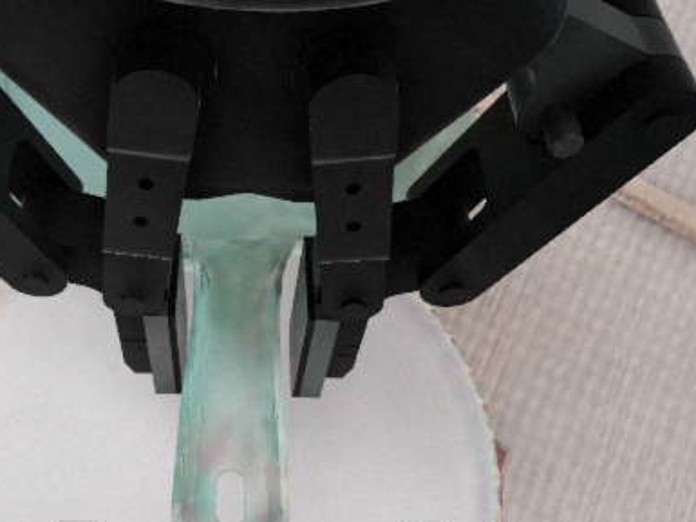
- the wooden drumstick @ (642, 201) / the spot at (469, 80) distance: 15.3 in.
- lens-to-wooden drumstick @ (642, 201) distance: 18.8 in.
- real distance the spot at (324, 165) to the spot at (49, 302): 7.7 in.
